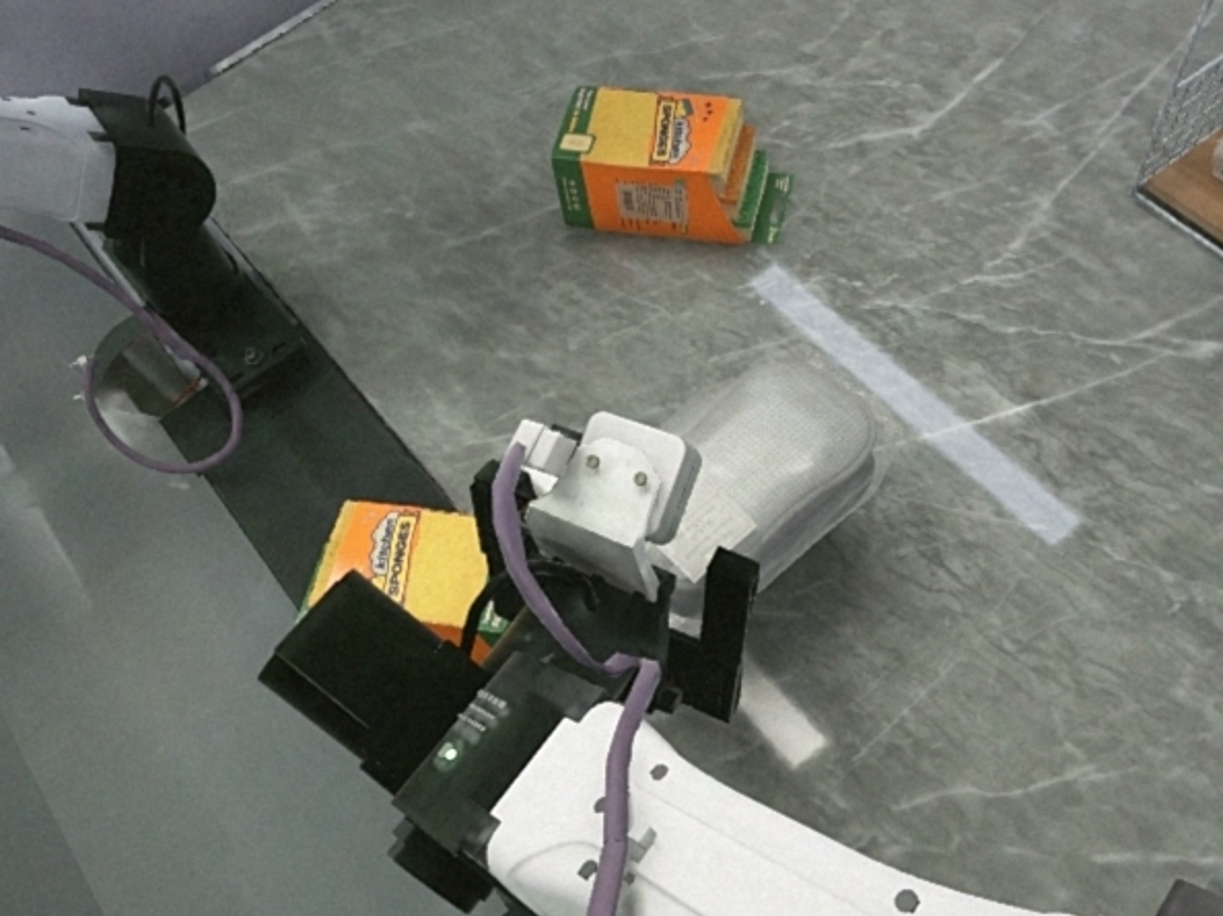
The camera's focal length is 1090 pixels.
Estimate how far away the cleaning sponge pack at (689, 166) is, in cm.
81.6
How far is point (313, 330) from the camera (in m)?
0.800
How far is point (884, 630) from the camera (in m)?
0.642
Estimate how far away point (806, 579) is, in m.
0.663
